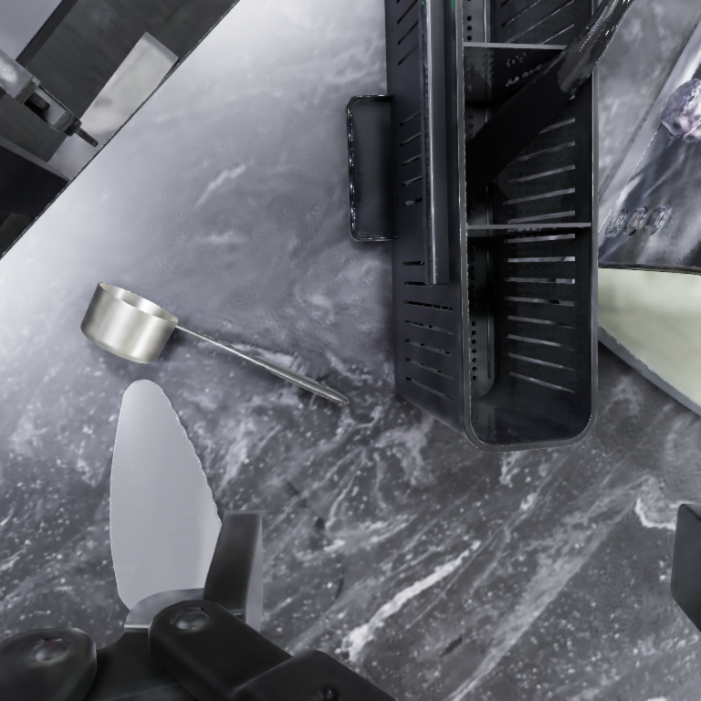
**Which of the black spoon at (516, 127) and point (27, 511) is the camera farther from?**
Point (27, 511).

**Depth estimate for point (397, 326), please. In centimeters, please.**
Around 41.4 cm.

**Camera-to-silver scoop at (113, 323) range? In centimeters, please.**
Around 35.7 cm.

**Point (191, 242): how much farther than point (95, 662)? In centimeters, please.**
Around 29.5 cm.

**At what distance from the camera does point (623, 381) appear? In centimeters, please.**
Around 45.4 cm.

